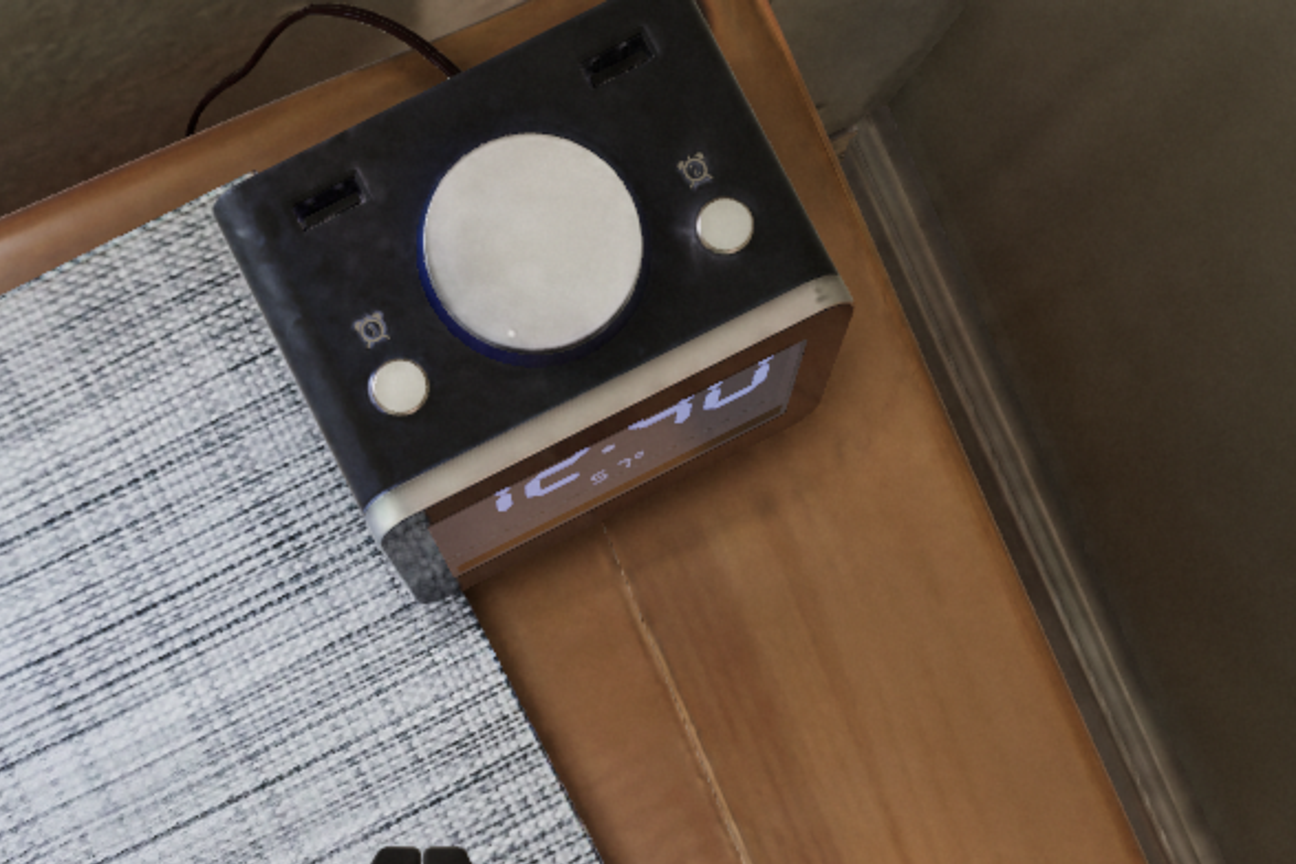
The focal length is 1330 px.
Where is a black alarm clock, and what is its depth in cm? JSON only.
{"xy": [437, 274], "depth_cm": 23.7}
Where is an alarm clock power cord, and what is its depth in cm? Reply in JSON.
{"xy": [221, 87], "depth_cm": 35.0}
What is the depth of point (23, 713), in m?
0.299
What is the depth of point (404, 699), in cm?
29.8
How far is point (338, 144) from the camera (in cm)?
24.2
